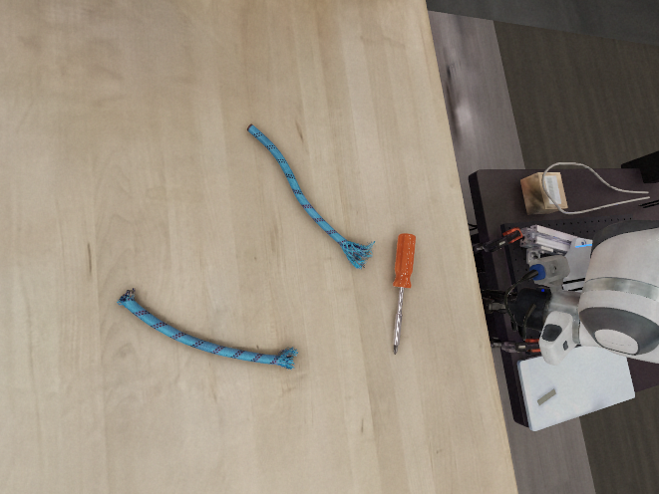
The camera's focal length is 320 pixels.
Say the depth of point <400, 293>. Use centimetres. 50.6 cm
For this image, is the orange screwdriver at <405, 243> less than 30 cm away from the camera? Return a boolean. false
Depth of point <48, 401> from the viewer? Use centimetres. 37.3 cm
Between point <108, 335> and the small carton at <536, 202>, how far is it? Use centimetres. 88.7 cm
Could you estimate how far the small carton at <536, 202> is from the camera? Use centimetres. 77.6 cm
